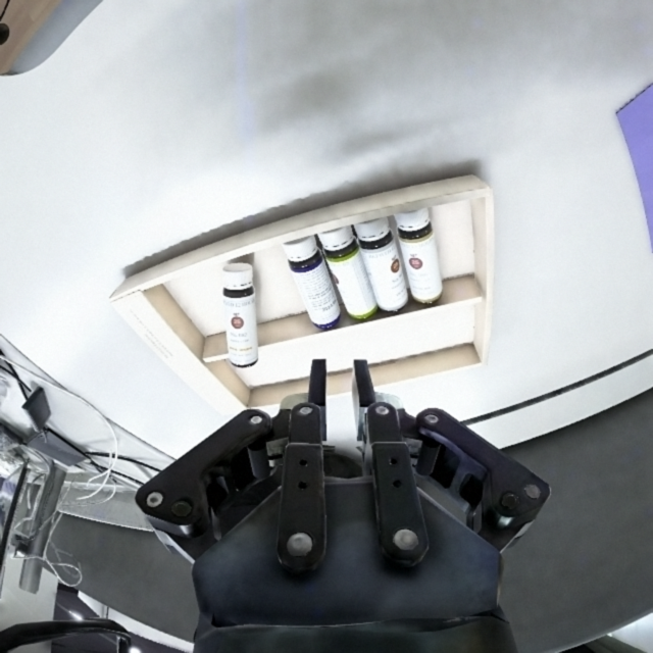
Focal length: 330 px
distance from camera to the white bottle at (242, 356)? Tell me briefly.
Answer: Around 9.6 inches.
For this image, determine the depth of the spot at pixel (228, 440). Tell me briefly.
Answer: About 4.2 inches.
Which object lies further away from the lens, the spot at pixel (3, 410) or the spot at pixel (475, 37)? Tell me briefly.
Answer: That would be the spot at pixel (3, 410).
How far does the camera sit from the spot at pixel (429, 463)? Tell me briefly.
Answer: I'd say 4.4 inches.
